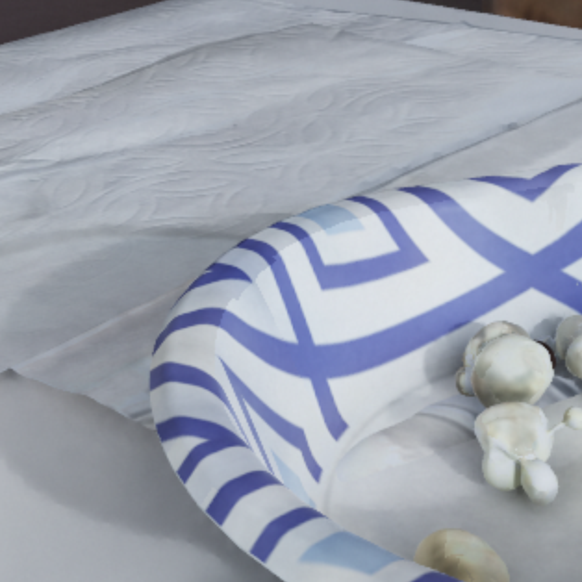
### What distance separates the popcorn near (505, 442) from the camera? Answer in inches.
8.1 inches

### Find the distance between the surface at (52, 477) and the popcorn near (505, 442). Answer in inches.
3.4 inches

### Of the surface at (191, 480) and the surface at (25, 505), which one is farther from the camera?
The surface at (25, 505)

### Say the depth of the surface at (52, 477). Answer in inches.
9.0 inches

### how far away is the surface at (466, 325) from the camera in this shot
Answer in inches.
9.7 inches

### Identify the one closer to the camera: the surface at (527, 488) or the surface at (247, 93).
The surface at (527, 488)

### Depth reading at the surface at (69, 560)? Answer in inches.
8.1 inches

### Any idea how far the surface at (527, 488) is from the surface at (25, 505)? Answer in inches.
3.6 inches

